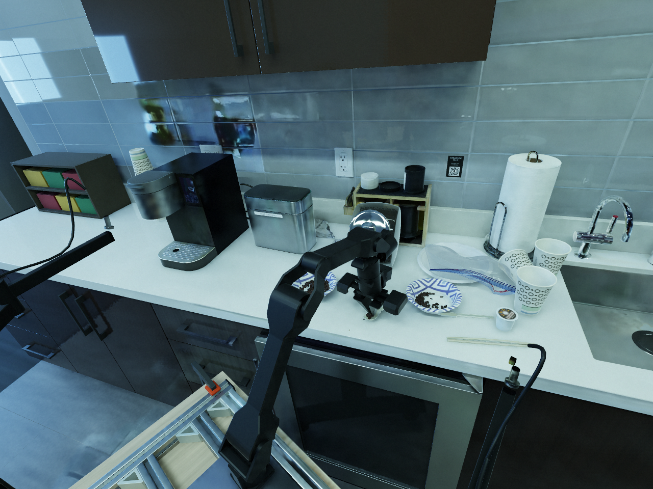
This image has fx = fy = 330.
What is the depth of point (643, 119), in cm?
91.2
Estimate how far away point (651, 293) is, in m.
1.038
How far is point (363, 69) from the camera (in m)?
1.083
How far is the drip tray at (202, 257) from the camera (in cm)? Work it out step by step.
Physical size ≈ 20.6 cm
Edge pixels: (158, 252), (211, 260)
Size in the image = √((211 - 158)² + (260 - 252)²) = 54 px
Distance from the camera = focal length × physical size / size in the image = 330 × 20.6 / 54 = 125.9 cm
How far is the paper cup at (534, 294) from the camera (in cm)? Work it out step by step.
Physical size ≈ 13.3 cm
Edge pixels: (533, 316), (537, 266)
Size in the image = √((537 - 533)² + (316 - 266)²) = 50 px
Distance from the camera = focal length × physical size / size in the image = 330 × 13.3 / 50 = 87.8 cm
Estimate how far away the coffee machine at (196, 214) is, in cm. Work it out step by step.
Physical size ≈ 34.9 cm
Edge pixels: (174, 159), (210, 246)
Size in the image = √((210 - 174)² + (246 - 159)²) = 94 px
Distance from the camera = focal length × physical size / size in the image = 330 × 34.9 / 94 = 122.5 cm
